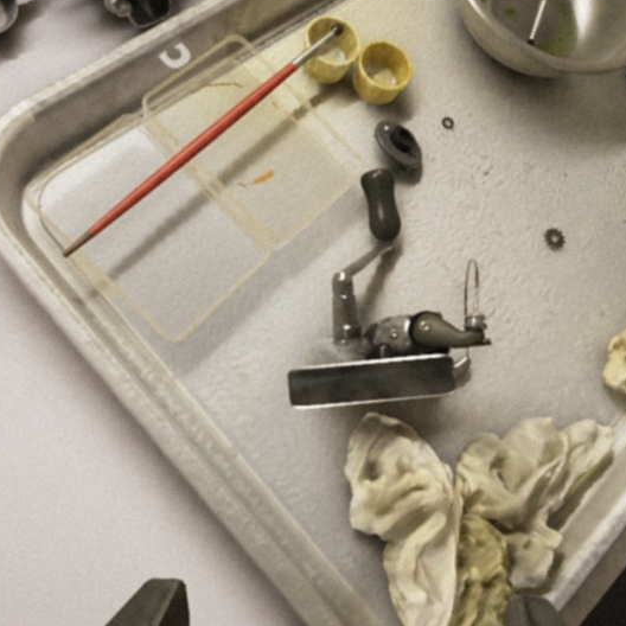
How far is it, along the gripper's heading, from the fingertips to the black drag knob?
11.8 in
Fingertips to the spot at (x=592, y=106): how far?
15.8 in
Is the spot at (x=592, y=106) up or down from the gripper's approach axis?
down
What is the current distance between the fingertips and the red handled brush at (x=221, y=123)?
10.8 in
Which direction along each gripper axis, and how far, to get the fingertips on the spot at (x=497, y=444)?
right by 2.4 in, down by 5.6 in and forward by 8.1 in
